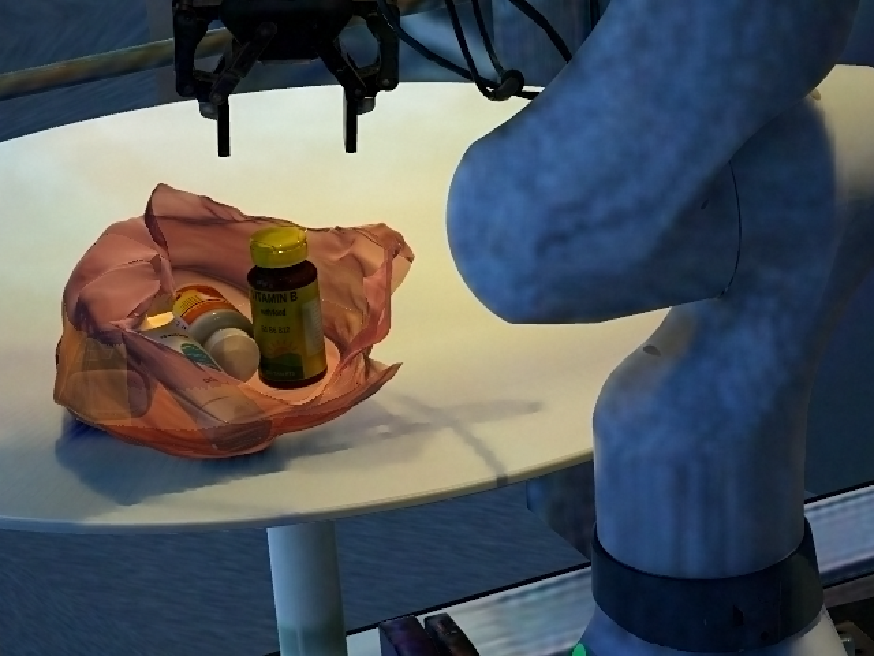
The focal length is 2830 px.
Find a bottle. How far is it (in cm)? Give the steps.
Location: (294, 362)
Edges: (281, 268), (294, 389)
Size in the image = sqrt((294 - 281)^2 + (389 - 268)^2) = 122 px
True size ≈ 8.8 cm
Distance = focal length * true size / size in the image = 2830 * 8.8 / 122 = 204.1 cm
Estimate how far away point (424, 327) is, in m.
2.089
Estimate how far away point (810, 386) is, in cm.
146.0
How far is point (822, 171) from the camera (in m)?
1.401
